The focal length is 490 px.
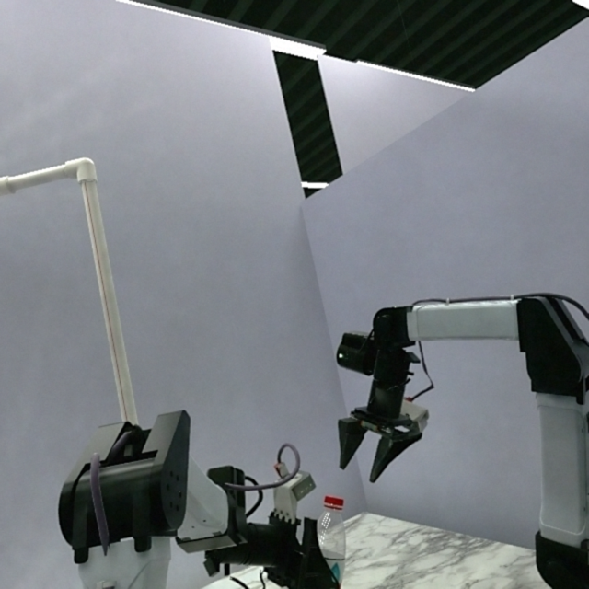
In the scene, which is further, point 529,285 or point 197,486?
point 529,285

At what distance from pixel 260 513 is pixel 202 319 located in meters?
0.518

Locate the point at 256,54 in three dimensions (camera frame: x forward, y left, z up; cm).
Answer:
(160.6, 12.4, 78.0)

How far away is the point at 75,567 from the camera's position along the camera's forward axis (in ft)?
3.330

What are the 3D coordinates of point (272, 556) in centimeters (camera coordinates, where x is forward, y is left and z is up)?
(71.1, 3.1, -37.7)

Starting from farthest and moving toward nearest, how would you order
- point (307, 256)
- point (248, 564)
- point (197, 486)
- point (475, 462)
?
point (307, 256) > point (475, 462) > point (248, 564) > point (197, 486)

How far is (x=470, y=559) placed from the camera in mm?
990

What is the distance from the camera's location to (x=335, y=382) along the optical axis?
1.489m

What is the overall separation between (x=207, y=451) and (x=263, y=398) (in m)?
0.208

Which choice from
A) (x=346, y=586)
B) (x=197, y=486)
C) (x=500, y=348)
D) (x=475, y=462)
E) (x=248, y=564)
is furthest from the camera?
(x=475, y=462)

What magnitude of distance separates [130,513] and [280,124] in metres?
1.398

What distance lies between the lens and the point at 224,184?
1423 millimetres

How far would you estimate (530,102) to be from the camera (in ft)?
3.158

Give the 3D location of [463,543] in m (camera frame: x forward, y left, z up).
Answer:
(1.067, -0.365, -0.538)

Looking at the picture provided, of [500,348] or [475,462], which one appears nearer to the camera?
[500,348]

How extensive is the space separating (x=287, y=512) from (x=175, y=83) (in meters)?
1.188

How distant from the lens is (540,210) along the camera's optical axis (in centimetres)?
96.6

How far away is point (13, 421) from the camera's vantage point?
1009 mm

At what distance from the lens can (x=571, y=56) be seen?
0.897 m

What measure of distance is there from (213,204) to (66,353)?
1.833 feet

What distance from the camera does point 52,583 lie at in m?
0.987

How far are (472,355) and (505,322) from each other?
18.39 inches

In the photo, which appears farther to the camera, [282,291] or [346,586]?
[282,291]
